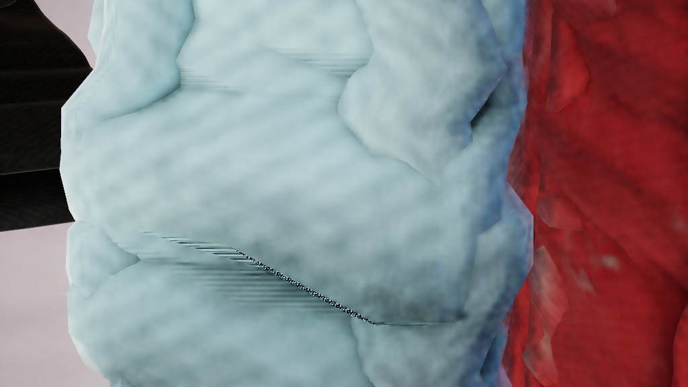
<question>Is pixel (474, 175) nearer to the point the photo was taken from than pixel (676, 292)? Answer yes or no.</question>
<answer>yes</answer>
<question>Which is closer to the camera if you compare pixel (250, 147) and pixel (622, 33)? Reply in plain English.</question>
<answer>Pixel (250, 147) is closer.</answer>
<question>How far off is pixel (586, 280) from whoever took this picture, in m? Reply in plain English.</question>
<answer>Looks like 0.194 m.</answer>
<question>Can you tell how far pixel (280, 38) is from the camera, in m? Reply in plain English.</question>
<answer>Maybe 0.074 m.</answer>
<question>Check: pixel (367, 17) nearer than 0.1 m to camera? Answer yes or no.</question>
<answer>yes</answer>
<question>Quick check: how far is pixel (280, 38) from pixel (367, 17), in m? Reply in plain English.</question>
<answer>Roughly 0.010 m in a straight line.</answer>
